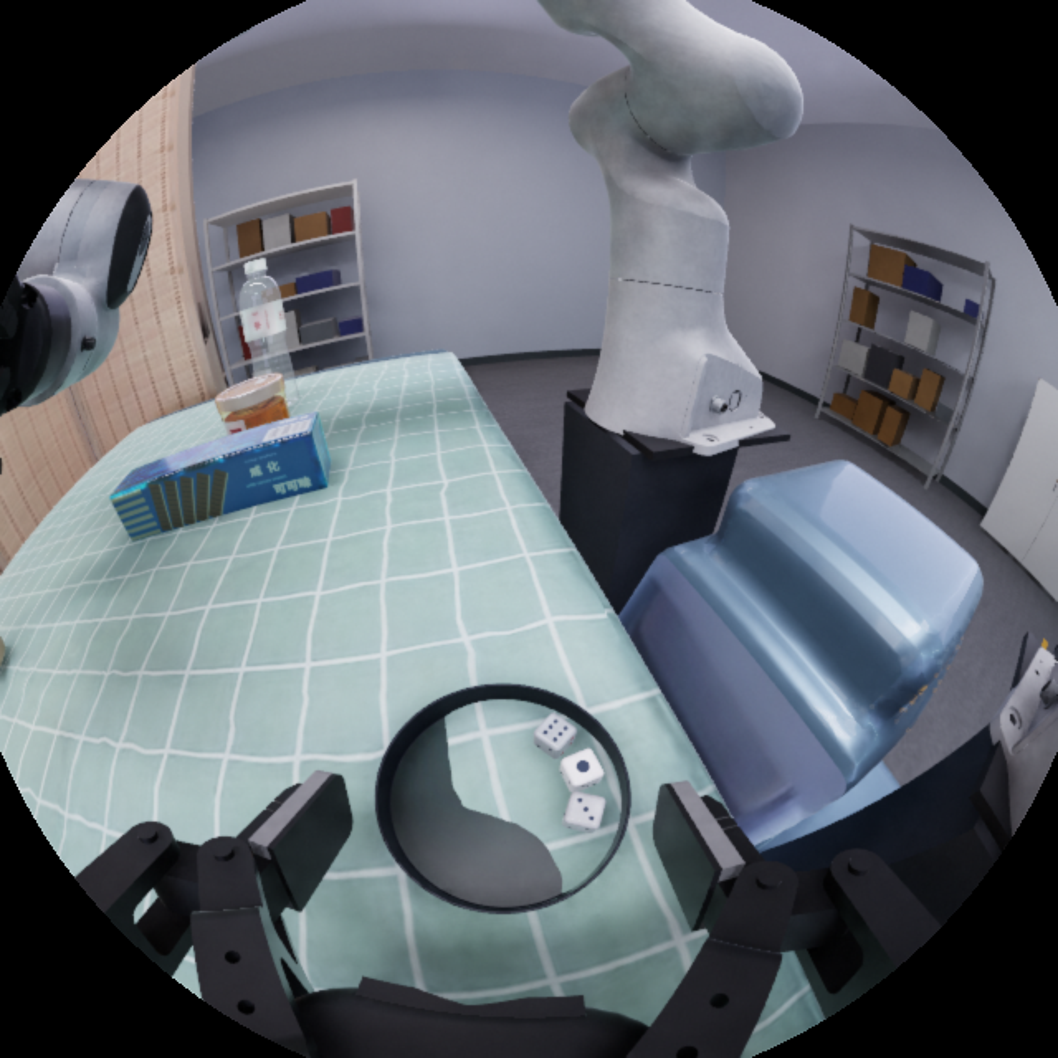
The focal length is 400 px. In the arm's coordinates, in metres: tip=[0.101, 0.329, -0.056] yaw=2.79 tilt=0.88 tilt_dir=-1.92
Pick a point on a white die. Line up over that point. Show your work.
White die: at (581, 777)
Going straight down, the gripper lands at: (504, 820)
Offset right in the image ~ 0.024 m
Offset up in the image ~ 0.012 m
Image right, in the arm's axes = (cos(yaw), sin(yaw)) = (cos(2.79), sin(2.79)) = (-0.939, 0.344)
Image up, in the arm's axes = (-sin(yaw), cos(yaw)) = (-0.344, -0.939)
Move = offset right * image right + offset up * image up = 0.024 * (-0.939, 0.344) + 0.012 * (-0.344, -0.939) = (-0.027, -0.003) m
Target = tip + move = (0.101, 0.329) + (-0.027, -0.003) = (0.074, 0.326) m
Distance to move = sqrt((-0.027)**2 + (-0.003)**2) = 0.027 m
Lined up before the move (within 0.02 m)? 0.027 >= 0.02, so no
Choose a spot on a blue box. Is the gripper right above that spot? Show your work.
Blue box: at (156, 488)
Going straight down, the gripper lands at: (504, 820)
Offset right in the image ~ -0.288 m
Offset up in the image ~ 0.163 m
Image right, in the arm's axes = (cos(yaw), sin(yaw)) = (cos(2.79), sin(2.79)) = (-0.939, 0.344)
Image up, in the arm's axes = (-sin(yaw), cos(yaw)) = (-0.344, -0.939)
Move = offset right * image right + offset up * image up = -0.288 * (-0.939, 0.344) + 0.163 * (-0.344, -0.939) = (0.214, -0.252) m
Target = tip + move = (0.101, 0.329) + (0.214, -0.252) = (0.315, 0.077) m
Distance to move = sqrt(0.214**2 + (-0.252)**2) = 0.331 m
Lined up (within 0.02 m)? 0.331 >= 0.02, so no
